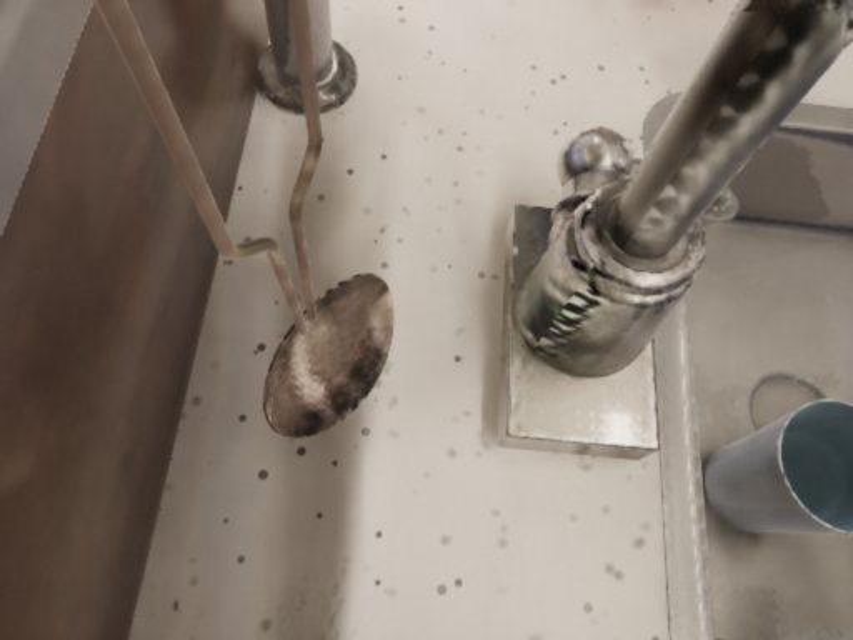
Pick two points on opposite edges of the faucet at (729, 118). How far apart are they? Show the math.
Real size ≈ 1.9 cm
Edges: (688, 83), (761, 146)
Size in the image = √((761 - 688)² + (146 - 83)²) = 96 px
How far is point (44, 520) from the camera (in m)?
0.14
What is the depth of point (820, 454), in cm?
26.2
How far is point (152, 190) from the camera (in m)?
0.18
